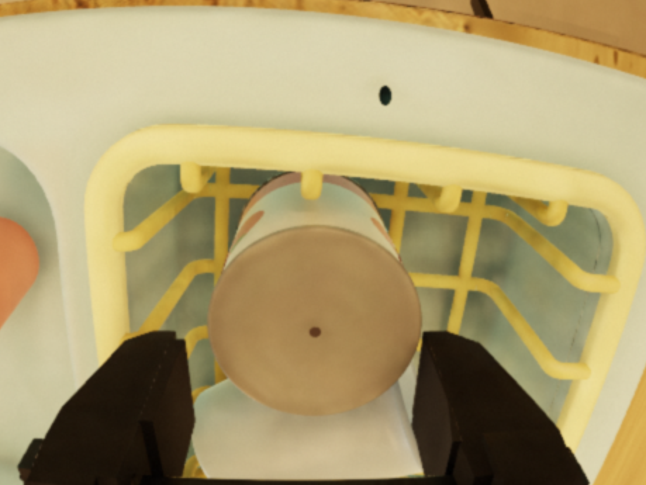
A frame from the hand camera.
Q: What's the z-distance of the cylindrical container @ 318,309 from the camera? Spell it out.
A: eleven centimetres
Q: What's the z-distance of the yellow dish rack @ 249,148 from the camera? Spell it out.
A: eleven centimetres
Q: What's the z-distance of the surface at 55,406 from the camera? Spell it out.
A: twenty centimetres
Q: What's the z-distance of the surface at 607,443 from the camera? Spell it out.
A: fifteen centimetres
